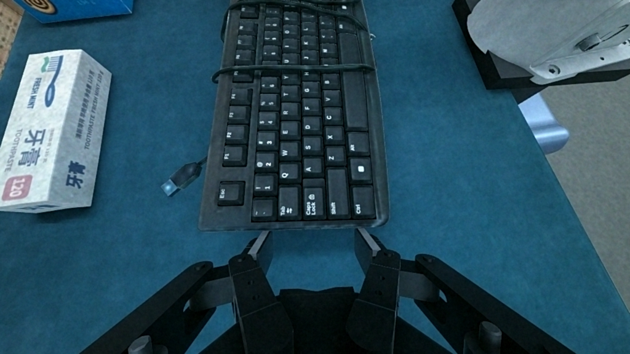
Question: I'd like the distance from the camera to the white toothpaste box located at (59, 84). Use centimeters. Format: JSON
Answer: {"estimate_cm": 21.5}

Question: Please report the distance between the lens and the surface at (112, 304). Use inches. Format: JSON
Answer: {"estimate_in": 7.5}

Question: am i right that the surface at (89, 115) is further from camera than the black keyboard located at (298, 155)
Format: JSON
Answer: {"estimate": true}

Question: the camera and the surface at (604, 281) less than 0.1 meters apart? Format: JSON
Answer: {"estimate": false}

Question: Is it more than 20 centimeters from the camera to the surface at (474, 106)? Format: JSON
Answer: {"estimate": true}

